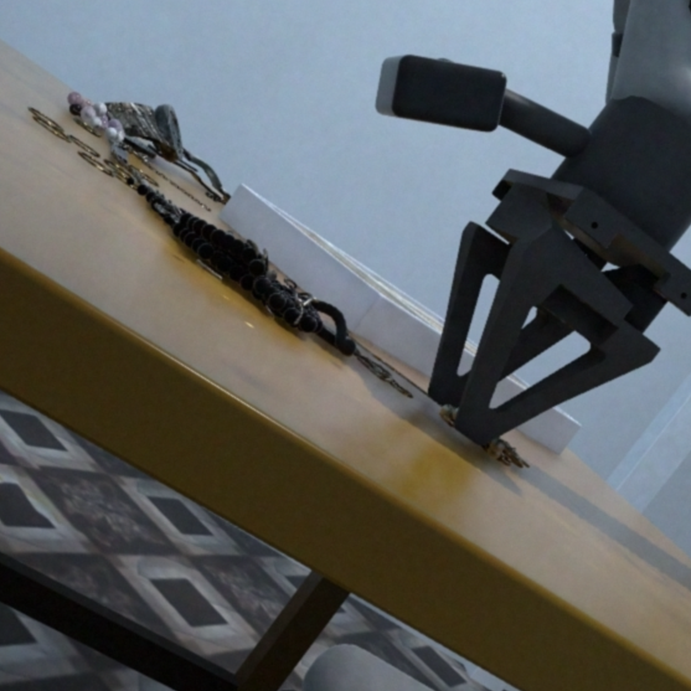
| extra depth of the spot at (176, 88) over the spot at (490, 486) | 1.26 metres |
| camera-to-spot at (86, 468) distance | 1.63 metres |
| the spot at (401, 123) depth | 1.71 metres |
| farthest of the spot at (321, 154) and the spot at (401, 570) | the spot at (321, 154) |
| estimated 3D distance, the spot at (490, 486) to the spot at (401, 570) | 0.12 metres |
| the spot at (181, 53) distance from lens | 1.63 metres |
